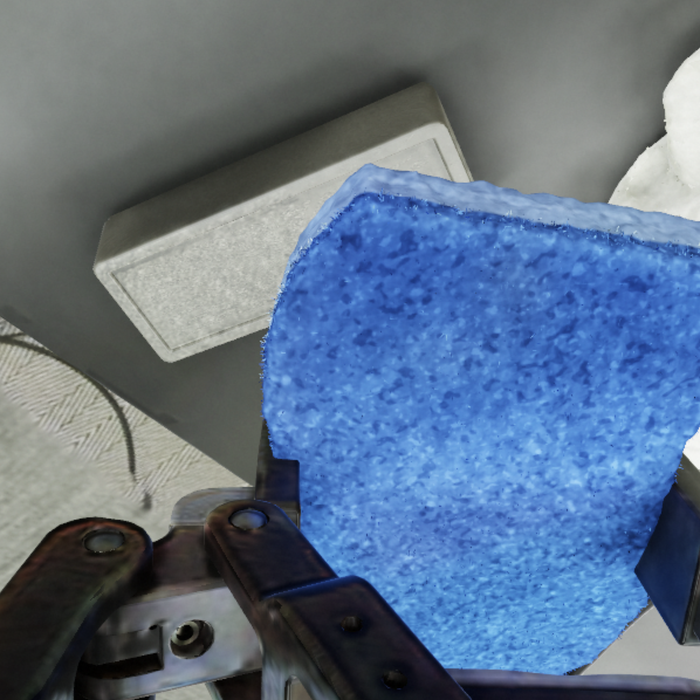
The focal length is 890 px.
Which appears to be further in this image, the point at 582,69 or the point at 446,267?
the point at 582,69

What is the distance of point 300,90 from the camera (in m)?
0.29

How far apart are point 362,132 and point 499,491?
160 mm

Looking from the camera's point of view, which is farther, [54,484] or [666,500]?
[54,484]

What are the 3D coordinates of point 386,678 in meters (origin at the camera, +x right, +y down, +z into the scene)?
(0.004, 0.032, 0.087)

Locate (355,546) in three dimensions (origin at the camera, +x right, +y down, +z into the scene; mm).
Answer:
(1, 34, 154)

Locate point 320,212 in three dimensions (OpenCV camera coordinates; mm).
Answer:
(-4, -20, 129)

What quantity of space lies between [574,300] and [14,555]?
1654 mm

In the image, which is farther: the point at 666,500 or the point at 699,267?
the point at 666,500

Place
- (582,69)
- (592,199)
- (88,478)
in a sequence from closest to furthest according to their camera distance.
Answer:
(582,69), (592,199), (88,478)

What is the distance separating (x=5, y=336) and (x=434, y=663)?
1.28 meters

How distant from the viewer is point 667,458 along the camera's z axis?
0.464 feet

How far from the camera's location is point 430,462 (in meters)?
0.14

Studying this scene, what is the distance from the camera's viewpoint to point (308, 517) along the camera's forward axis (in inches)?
5.90

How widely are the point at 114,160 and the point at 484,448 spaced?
0.21 meters

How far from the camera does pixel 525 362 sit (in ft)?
0.43

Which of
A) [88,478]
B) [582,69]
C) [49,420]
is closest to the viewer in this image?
[582,69]

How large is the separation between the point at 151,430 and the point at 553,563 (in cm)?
129.8

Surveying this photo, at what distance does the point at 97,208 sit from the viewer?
0.31 m

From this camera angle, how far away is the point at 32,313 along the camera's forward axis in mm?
341

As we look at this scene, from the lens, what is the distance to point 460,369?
0.13 metres

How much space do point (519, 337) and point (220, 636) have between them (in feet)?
0.19

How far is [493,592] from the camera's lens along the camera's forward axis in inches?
6.45
